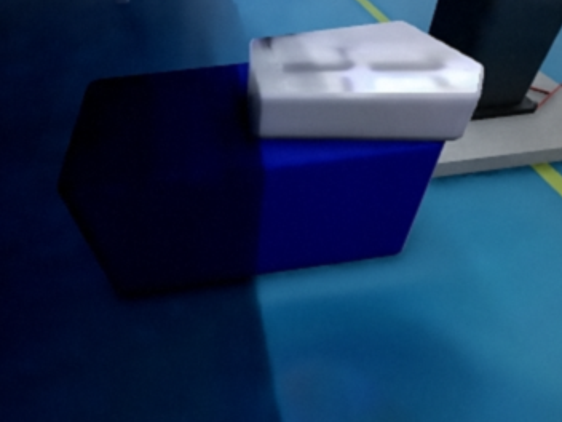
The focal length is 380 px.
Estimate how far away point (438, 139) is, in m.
0.414
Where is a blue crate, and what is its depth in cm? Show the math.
Pixel: (142, 211)
Endpoints: (57, 192), (442, 149)
Size in pixels = √((442 - 57)² + (192 - 149)²) = 387 px
Physical size ≈ 42.3 cm
Depth = focal length · physical size / size in pixels = 380 · 42.3 / 387 = 41.5 cm
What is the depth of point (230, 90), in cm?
52.2
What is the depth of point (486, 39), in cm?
62.4
